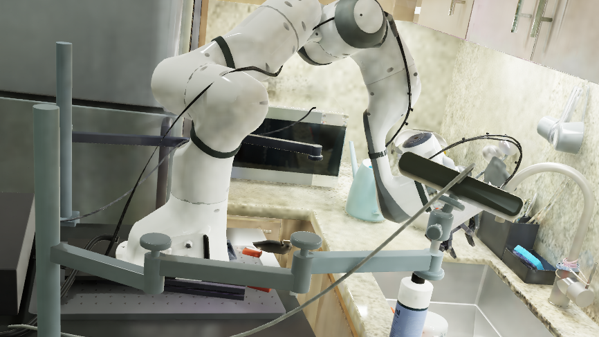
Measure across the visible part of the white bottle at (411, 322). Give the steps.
Real size ≈ 6.0 cm
Opposite edges: (392, 318), (423, 325)
Size in pixels = √((423 - 392)² + (325 - 318)²) = 32 px
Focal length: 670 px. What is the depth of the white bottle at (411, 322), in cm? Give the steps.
Depth = focal length · real size / size in pixels = 670 · 6.0 / 32 = 125.6 cm
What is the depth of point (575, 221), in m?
1.725
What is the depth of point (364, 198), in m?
2.073
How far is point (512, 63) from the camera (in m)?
2.121
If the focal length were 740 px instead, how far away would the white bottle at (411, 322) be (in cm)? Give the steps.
Depth = focal length · real size / size in pixels = 740 · 6.0 / 32 = 138.8 cm
